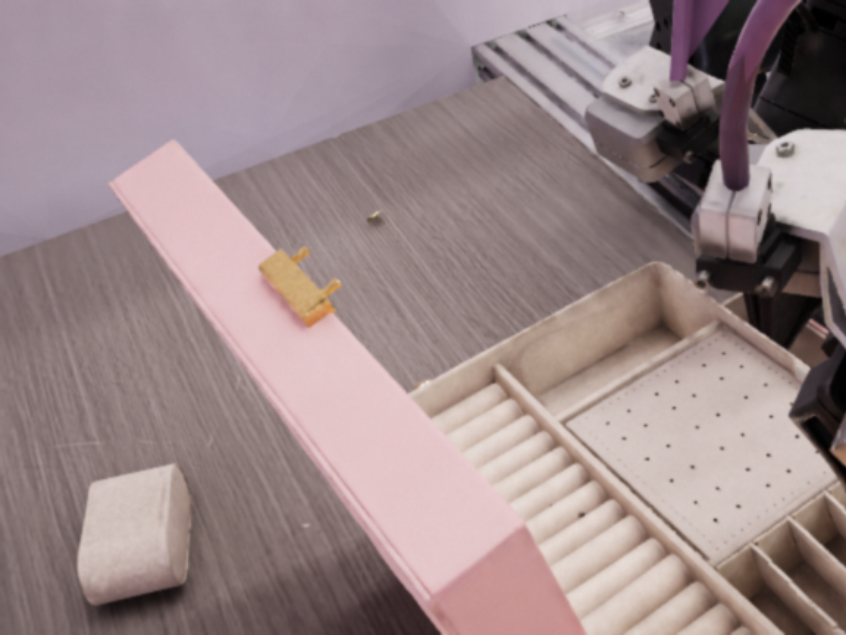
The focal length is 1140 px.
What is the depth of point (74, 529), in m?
0.61
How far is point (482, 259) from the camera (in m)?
0.75
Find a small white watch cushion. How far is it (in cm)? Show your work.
Location: (121, 526)
Edge pixels: (79, 547), (190, 521)
Apparent size = √((190 - 79)² + (547 - 521)²) = 114 px
Actual size ≈ 5.8 cm
Distance = focal length × actual size / apparent size = 1140 × 5.8 / 114 = 58.0 cm
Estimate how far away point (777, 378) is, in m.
0.52
